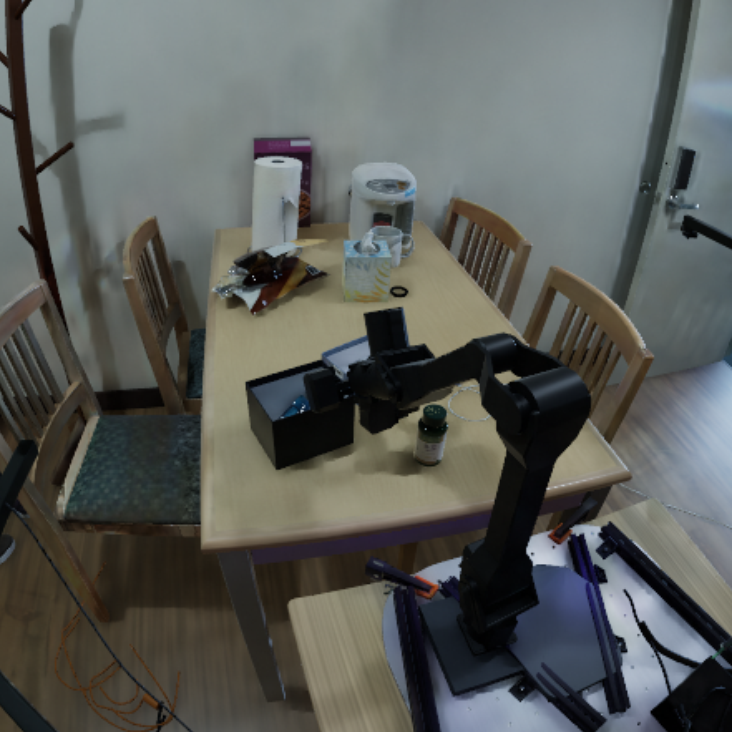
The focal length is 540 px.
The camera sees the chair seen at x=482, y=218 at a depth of 1.80 m.
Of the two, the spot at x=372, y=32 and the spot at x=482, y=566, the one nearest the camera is the spot at x=482, y=566.
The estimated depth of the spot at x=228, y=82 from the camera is 1.54 m.
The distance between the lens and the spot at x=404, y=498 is 0.86 m.
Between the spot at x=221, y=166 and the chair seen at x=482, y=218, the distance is 0.91 m.
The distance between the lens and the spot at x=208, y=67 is 1.49 m.
